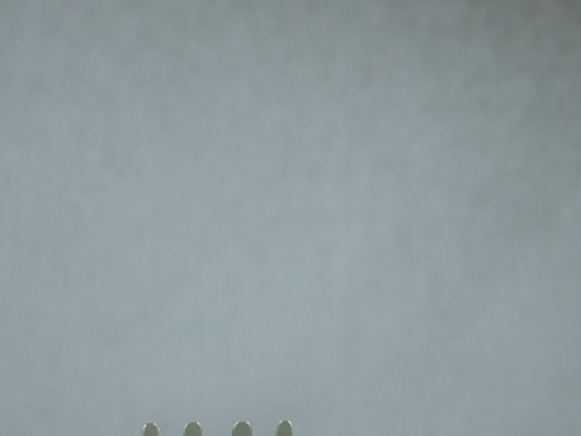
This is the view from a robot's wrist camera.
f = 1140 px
Input: How far away does pixel (8, 289) sit from the point where this was shot? [metres] Just the number.
Output: 0.221
Input: How far is pixel (259, 255) from me, looking through this camera? [metres] Just the number.
Output: 0.225
Input: What depth does the camera see pixel (17, 88) at? [metres] Just the number.
Output: 0.235
